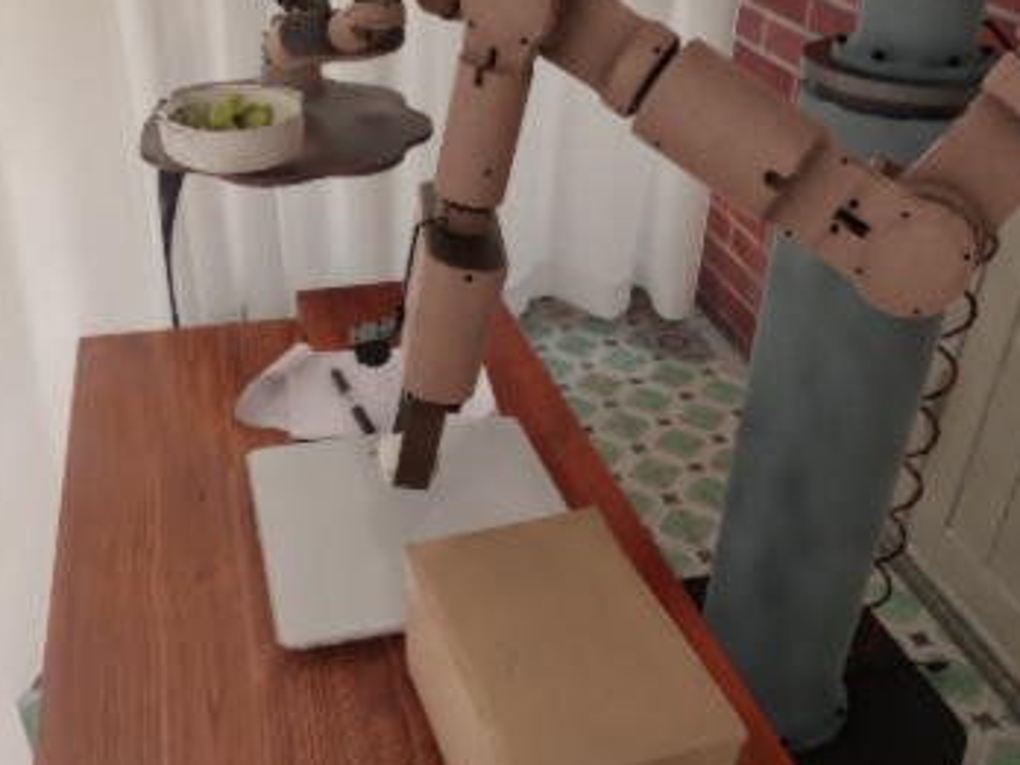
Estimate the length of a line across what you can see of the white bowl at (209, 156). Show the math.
Physical size ≈ 15.9 cm
Opposite edges: (161, 128), (301, 128)
Apparent size = 301 − 161 = 140 px
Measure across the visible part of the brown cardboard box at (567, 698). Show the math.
Physical size ≈ 17.9 cm
Opposite edges: (439, 749), (691, 650)
Apparent size = √((691 − 439)² + (749 − 650)²) = 271 px
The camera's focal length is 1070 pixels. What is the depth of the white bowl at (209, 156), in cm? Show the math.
Distance = focal length × physical size / apparent size = 1070 × 15.9 / 140 = 121.5 cm
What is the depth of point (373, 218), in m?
1.853
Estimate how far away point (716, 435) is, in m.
1.955
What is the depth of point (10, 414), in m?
1.084
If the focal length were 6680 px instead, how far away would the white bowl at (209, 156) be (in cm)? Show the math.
Distance = focal length × physical size / apparent size = 6680 × 15.9 / 140 = 758.7 cm
